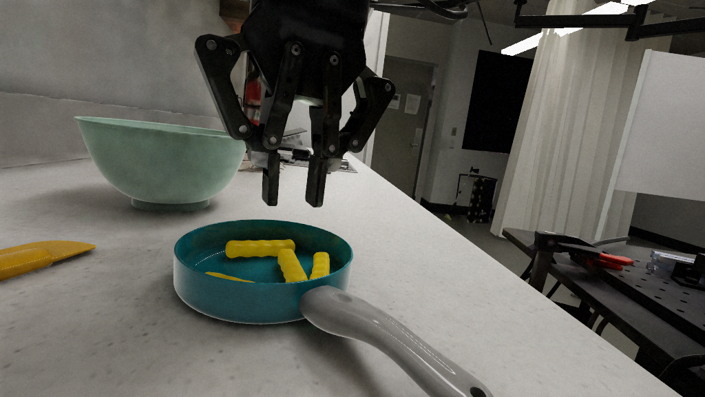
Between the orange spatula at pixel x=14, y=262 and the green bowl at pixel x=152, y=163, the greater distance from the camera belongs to the green bowl.
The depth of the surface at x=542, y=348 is 7.1in.
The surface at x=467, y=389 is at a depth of 4.2in.
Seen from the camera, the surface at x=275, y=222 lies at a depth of 10.5in.
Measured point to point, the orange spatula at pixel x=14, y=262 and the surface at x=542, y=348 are 12.1in apart.
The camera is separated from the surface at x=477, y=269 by 11.3in.
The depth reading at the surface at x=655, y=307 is 12.4in.
